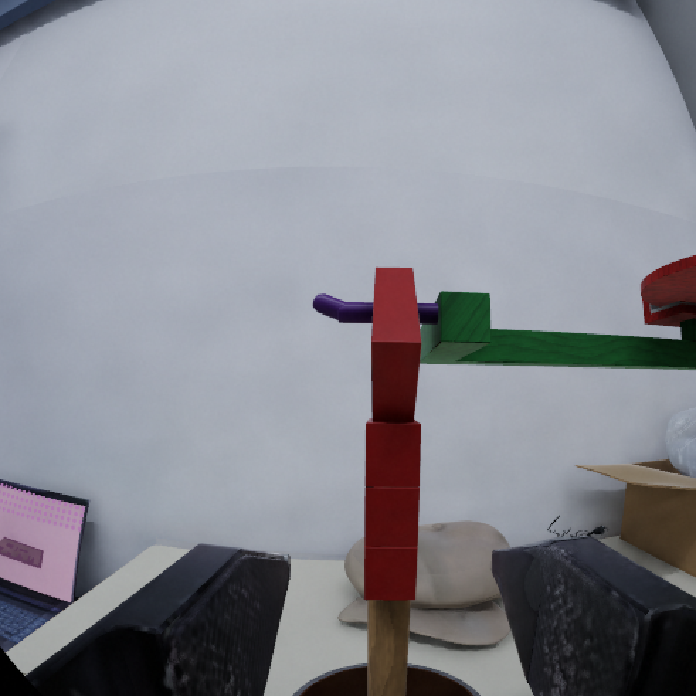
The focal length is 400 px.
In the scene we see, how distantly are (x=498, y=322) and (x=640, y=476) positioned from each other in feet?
1.155

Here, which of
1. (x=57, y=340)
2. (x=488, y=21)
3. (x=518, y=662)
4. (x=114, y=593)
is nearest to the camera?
(x=518, y=662)

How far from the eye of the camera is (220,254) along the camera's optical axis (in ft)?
2.275

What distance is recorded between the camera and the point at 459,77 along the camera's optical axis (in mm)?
736

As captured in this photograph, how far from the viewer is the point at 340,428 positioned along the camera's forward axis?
65.0 cm

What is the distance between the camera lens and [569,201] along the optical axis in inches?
27.24

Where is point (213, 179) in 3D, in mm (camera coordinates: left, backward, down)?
(268, -715, -331)

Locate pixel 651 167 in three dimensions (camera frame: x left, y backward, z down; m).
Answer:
(-0.712, -0.703, -0.453)

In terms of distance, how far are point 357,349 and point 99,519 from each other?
0.608 metres

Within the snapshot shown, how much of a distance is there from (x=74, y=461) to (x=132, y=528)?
18.0cm

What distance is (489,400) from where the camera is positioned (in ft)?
2.127

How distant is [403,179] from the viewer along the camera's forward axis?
0.703m

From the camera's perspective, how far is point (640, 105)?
0.729 meters

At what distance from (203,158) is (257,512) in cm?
68.4

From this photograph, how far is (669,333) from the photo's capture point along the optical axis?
65.3 cm

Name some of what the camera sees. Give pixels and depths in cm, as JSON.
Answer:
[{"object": "red-handled rod", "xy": [393, 525], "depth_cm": 9.5}]

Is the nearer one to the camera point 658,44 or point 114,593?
point 114,593

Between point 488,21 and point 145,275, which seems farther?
point 488,21
